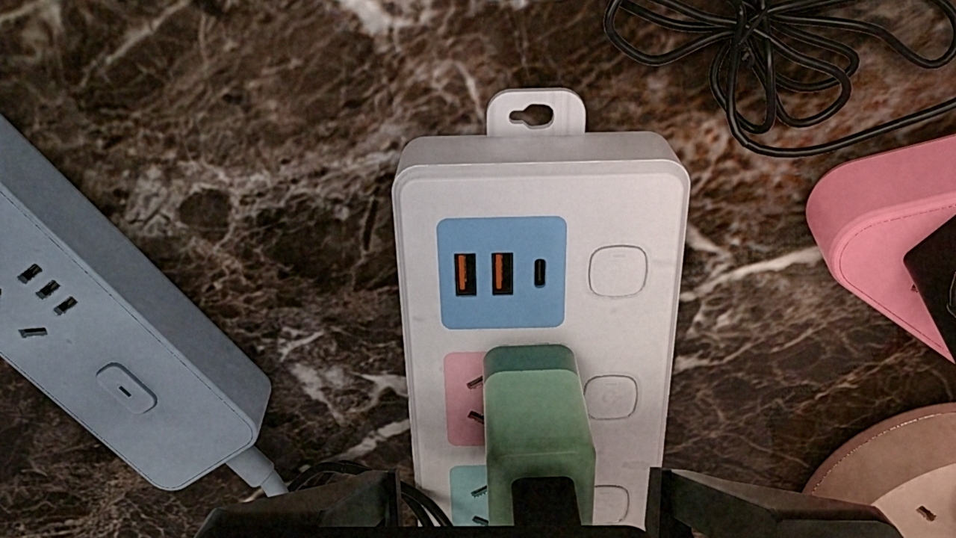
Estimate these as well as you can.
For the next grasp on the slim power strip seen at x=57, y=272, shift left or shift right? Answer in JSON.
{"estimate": "left"}
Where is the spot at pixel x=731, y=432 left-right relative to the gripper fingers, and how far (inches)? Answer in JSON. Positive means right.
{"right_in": 3.0}
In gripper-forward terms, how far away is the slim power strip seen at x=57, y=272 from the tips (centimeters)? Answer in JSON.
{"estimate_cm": 3.5}
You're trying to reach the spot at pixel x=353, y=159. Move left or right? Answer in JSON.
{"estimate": "left"}
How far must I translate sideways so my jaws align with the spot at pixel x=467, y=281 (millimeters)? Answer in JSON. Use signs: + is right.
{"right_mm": -14}
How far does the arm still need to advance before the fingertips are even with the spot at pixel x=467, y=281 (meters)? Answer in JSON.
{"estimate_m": 0.041}
